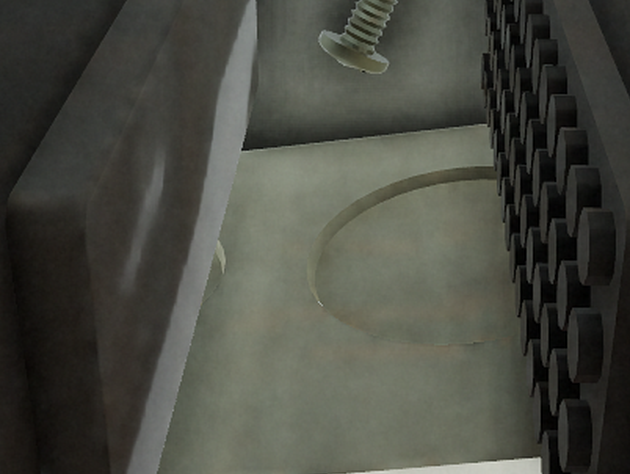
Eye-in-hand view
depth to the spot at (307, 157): 121 millimeters
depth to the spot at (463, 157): 116 millimeters
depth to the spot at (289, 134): 125 millimeters
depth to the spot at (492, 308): 97 millimeters
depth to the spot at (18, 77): 57 millimeters
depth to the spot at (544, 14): 71 millimeters
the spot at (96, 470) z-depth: 54 millimeters
